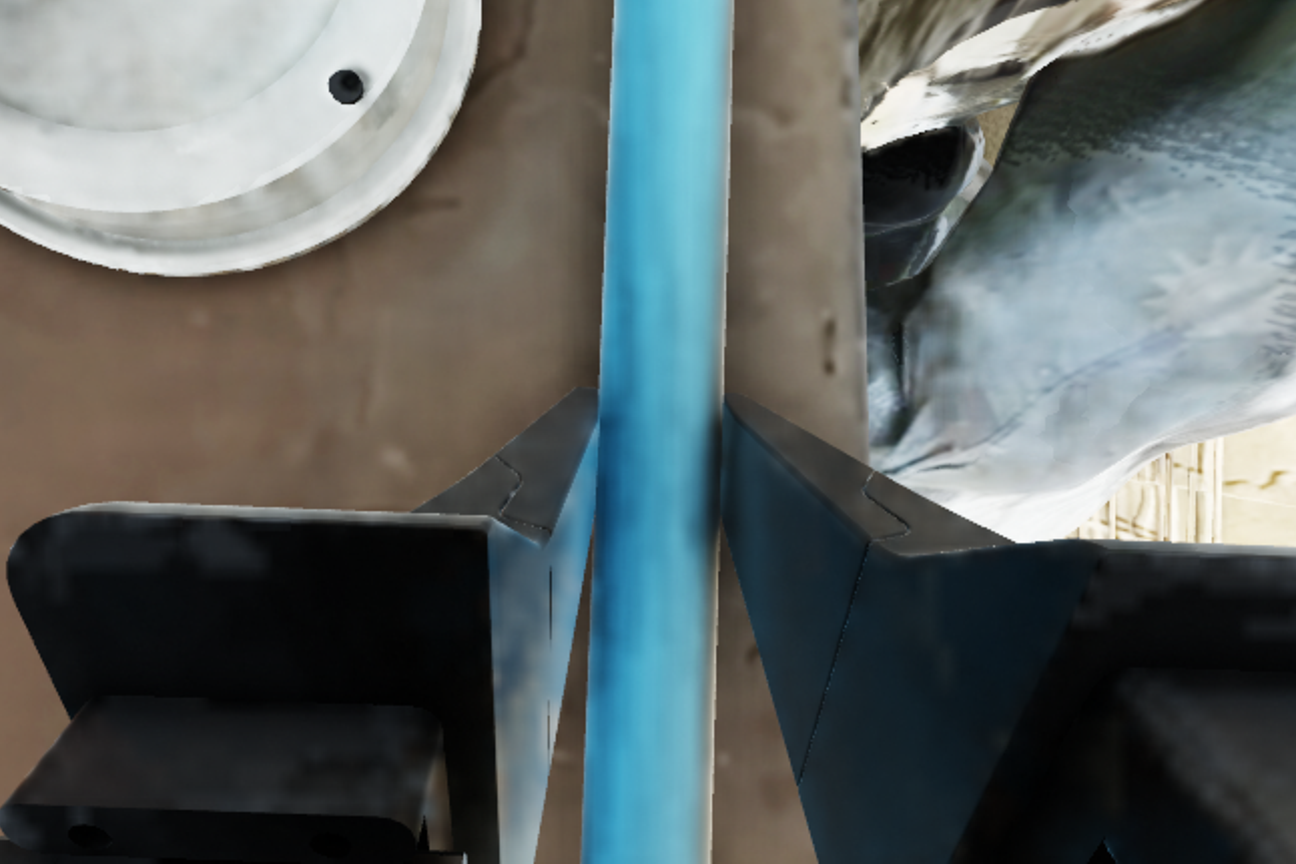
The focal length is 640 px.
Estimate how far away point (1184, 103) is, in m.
0.284
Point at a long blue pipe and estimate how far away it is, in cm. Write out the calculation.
Position in the image: (679, 247)
Endpoints: (600, 380), (723, 385)
Size in the image = sqrt((723 - 600)^2 + (385 - 380)^2) = 123 px
Actual size: about 2.0 cm
Distance = focal length * actual size / size in the image = 640 * 2.0 / 123 = 10.4 cm
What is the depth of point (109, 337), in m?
0.120
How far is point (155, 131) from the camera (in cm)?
10.2
